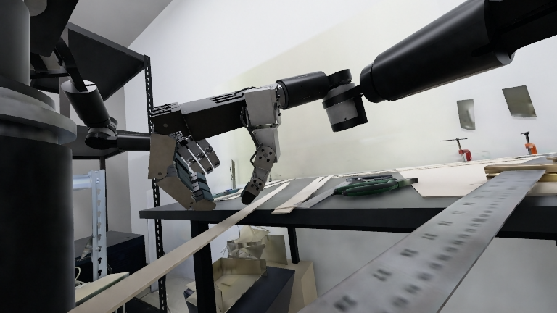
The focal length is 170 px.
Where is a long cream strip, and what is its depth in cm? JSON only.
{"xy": [292, 201], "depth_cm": 29.4}
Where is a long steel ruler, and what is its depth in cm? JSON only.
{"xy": [399, 268], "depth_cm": 8.3}
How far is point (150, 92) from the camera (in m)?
1.173
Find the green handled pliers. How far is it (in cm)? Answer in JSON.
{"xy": [392, 185], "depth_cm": 29.5}
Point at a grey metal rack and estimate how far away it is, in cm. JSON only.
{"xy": [97, 182], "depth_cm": 60.0}
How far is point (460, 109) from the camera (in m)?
0.724
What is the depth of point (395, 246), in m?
0.101
